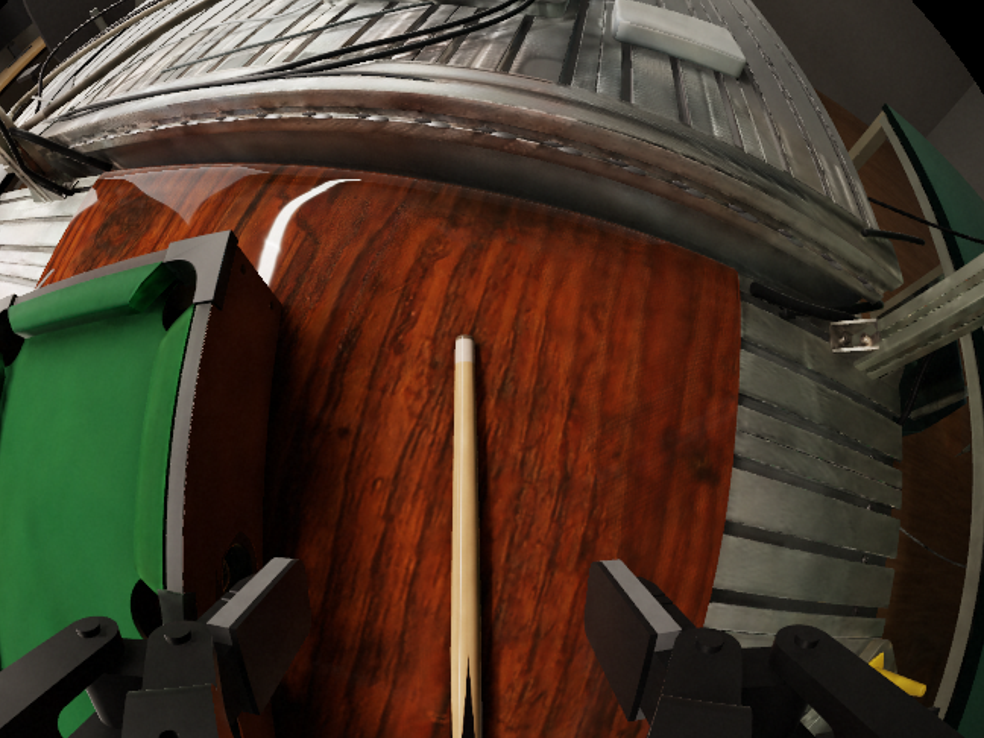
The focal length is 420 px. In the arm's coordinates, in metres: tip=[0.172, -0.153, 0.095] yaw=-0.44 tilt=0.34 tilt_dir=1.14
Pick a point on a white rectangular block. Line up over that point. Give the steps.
White rectangular block: at (679, 35)
Spot straight below the gripper: (453, 562)
Gap right in the image ≈ 0.171 m
Gap up in the image ≈ 0.350 m
Image right, in the arm's axes = (cos(yaw), sin(yaw)) = (cos(-0.44), sin(-0.44)) = (0.905, -0.426)
Image up, in the arm's axes = (-sin(yaw), cos(yaw)) = (0.426, 0.905)
Move = gap right × image right + gap up × image up = 0.171 × (0.905, -0.426) + 0.350 × (0.426, 0.905) = (0.304, 0.244) m
Target = tip + move = (0.172, -0.153) + (0.304, 0.244) = (0.476, 0.091) m
Length of the move = √(0.304² + 0.244²) = 0.390 m
Lined up to begin with (within 0.02 m)? 0.390 ≥ 0.02, so no
